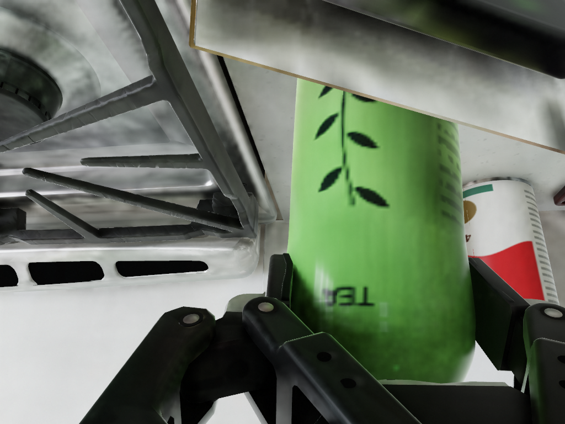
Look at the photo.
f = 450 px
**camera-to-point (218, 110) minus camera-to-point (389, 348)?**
Just about 0.153 metres.

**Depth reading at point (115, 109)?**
I'd estimate 0.221 metres.

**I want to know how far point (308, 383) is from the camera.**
Roughly 0.086 metres.

